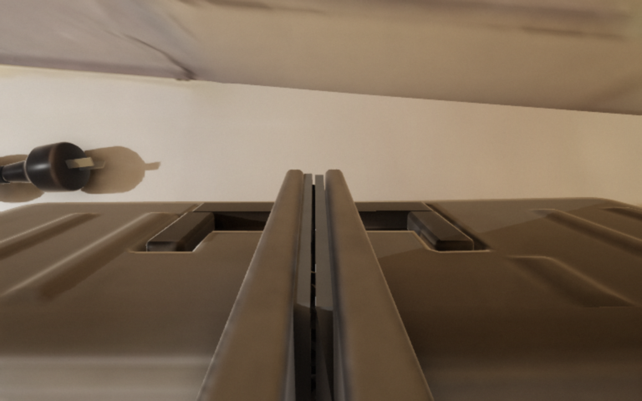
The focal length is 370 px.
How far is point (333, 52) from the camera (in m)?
0.263
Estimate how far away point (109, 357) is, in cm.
6.9
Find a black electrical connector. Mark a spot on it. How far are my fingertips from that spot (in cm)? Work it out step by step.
Where the fingertips would meet: pixel (314, 219), depth ≈ 9.2 cm
Black electrical connector: pixel (67, 161), depth ≈ 27.8 cm
Forward = object depth - fingertip depth = 27.8 - 9.2 = 18.6 cm
Right of the fingertips ≈ -18.9 cm
Down from the fingertips ≈ -3.4 cm
Straight-line distance = √(forward² + right² + down²) = √(18.6² + (-18.9)² + (-3.4)²) = 26.7 cm
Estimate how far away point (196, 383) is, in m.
0.068
